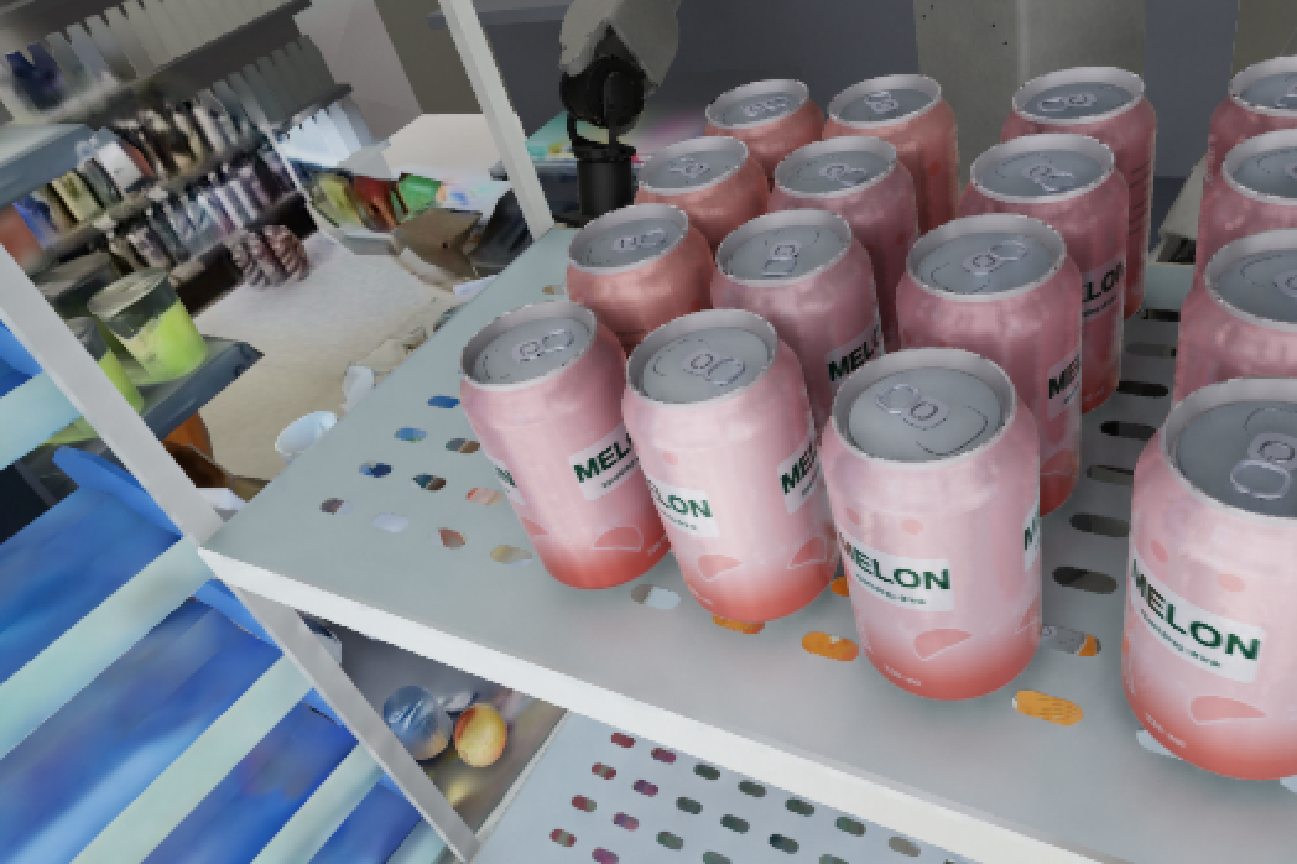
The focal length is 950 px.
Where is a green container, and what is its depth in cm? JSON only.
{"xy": [172, 340], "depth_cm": 120.9}
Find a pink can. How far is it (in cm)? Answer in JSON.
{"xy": [1288, 639], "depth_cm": 23.6}
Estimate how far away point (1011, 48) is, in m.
0.91
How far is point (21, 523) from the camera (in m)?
0.77
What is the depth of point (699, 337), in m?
0.34
